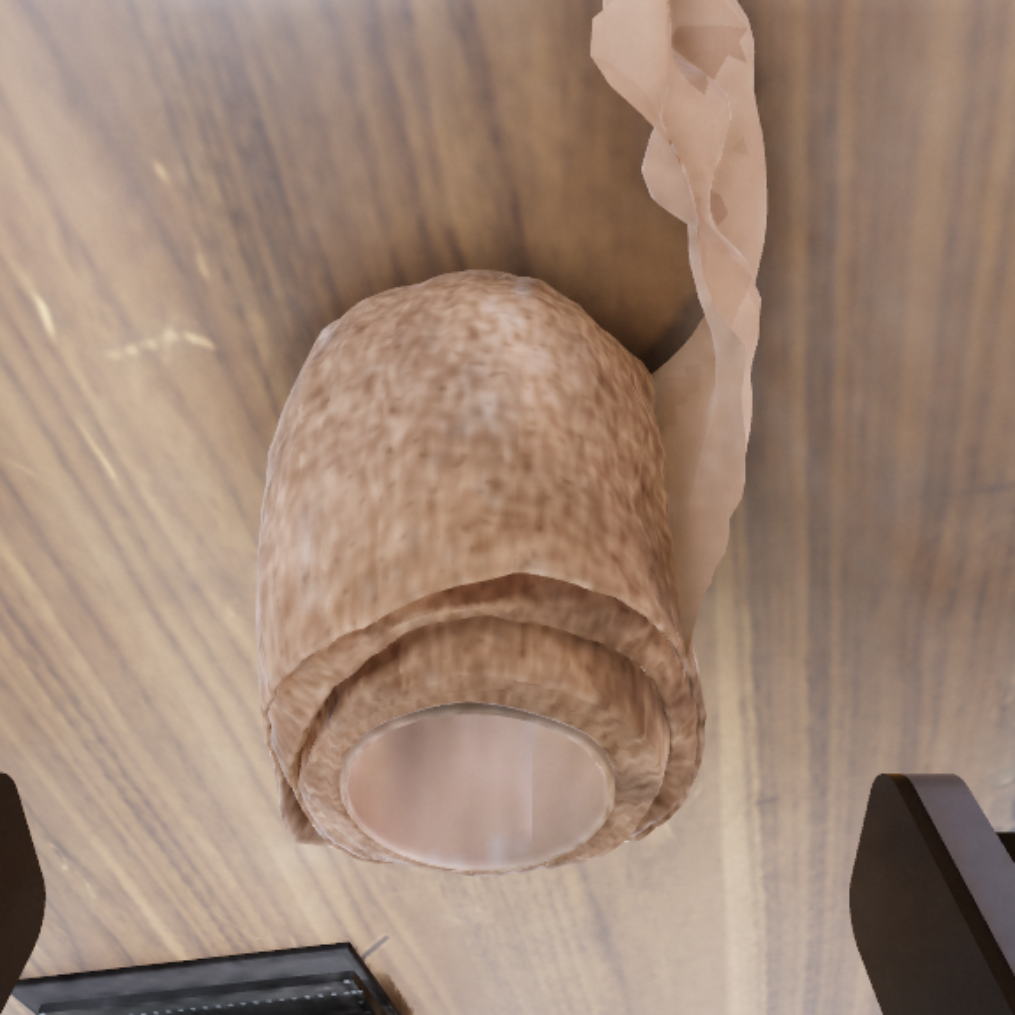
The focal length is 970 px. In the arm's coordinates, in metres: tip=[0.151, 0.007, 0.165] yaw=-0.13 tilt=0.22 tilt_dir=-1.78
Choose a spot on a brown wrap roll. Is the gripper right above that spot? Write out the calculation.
Brown wrap roll: at (503, 681)
Where the gripper would land: (478, 368)
Gap right in the picture ≈ 0.006 m
Gap up in the picture ≈ 0.009 m (as if seen from straight overhead; perspective puts the point's pixel below the landing spot)
Picture right, in the arm's axes = (cos(yaw), sin(yaw)) = (cos(-0.13), sin(-0.13)) = (0.992, -0.130)
Picture up, in the arm's axes = (-sin(yaw), cos(yaw)) = (0.130, 0.992)
Move = gap right · picture right + gap up · picture up = 0.006 · (0.992, -0.130) + 0.009 · (0.130, 0.992) = (0.007, 0.008) m
Target = tip + move = (0.151, 0.007) + (0.007, 0.008) = (0.158, 0.015) m
Distance to move = √(0.007² + 0.008²) = 0.011 m
Lined up (within 0.02 m)? 0.011 < 0.02, so yes
